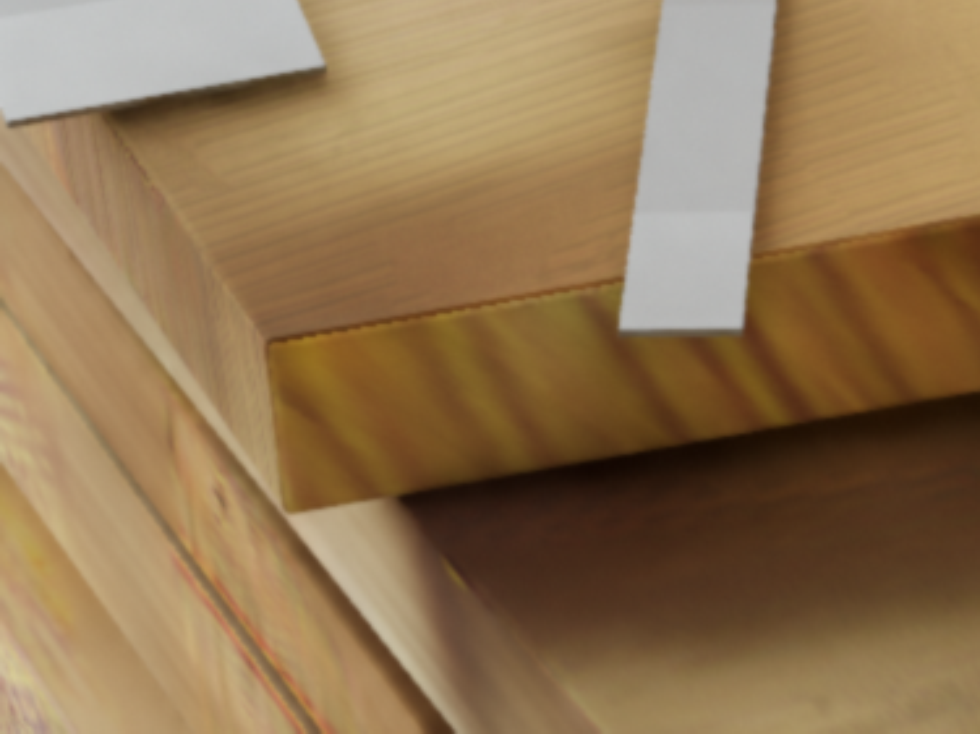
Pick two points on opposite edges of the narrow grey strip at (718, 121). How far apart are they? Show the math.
True size ~ 2.3 cm
Edge pixels: (648, 114), (762, 126)
Apparent size = sqrt((762 - 648)**2 + (126 - 114)**2) = 115 px
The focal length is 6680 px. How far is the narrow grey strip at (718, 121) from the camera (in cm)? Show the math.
Depth = focal length * true size / apparent size = 6680 * 2.3 / 115 = 133.6 cm
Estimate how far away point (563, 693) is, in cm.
119.4
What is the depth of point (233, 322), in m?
1.243
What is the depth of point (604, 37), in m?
1.310
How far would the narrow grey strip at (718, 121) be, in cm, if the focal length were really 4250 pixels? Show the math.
Depth = focal length * true size / apparent size = 4250 * 2.3 / 115 = 85.0 cm
